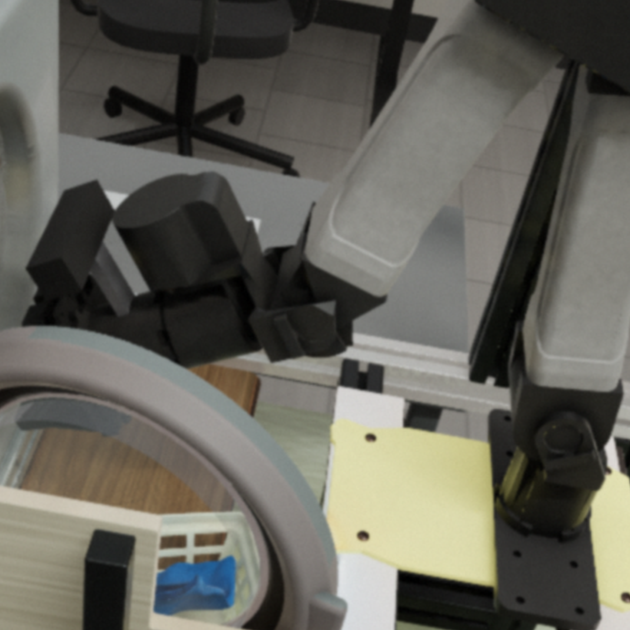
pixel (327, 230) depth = 615 millimeters
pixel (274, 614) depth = 553 millimeters
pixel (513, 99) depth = 560 millimeters
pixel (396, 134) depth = 580 millimeters
